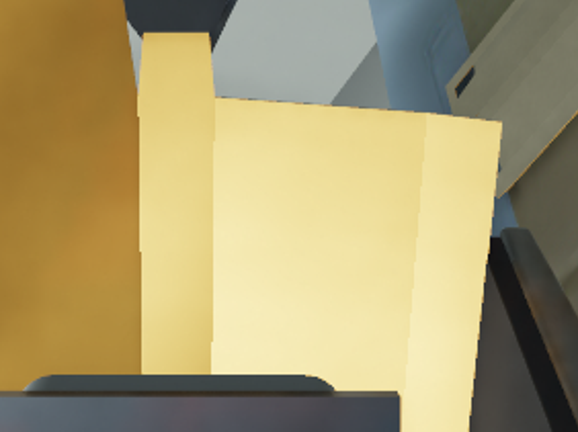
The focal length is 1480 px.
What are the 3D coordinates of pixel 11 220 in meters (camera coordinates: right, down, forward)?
(-0.037, 0.001, 0.196)

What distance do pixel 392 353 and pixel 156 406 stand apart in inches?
4.73

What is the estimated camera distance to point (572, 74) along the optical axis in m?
0.624

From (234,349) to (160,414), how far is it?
121mm

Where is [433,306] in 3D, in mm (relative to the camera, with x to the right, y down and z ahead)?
(20, 12, 203)

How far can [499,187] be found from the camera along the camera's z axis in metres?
0.653

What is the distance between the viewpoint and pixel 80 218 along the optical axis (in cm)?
19.9

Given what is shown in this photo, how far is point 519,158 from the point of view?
2.113 feet

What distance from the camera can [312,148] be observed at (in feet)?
0.640

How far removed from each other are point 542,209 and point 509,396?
1.466 feet

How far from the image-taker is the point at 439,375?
0.682 feet

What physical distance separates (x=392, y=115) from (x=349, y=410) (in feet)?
0.341

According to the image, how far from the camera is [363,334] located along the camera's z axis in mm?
207

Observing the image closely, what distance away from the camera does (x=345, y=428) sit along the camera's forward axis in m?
0.091

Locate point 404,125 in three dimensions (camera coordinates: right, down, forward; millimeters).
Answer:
(15, -12, 192)

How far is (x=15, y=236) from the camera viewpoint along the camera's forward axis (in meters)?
0.197
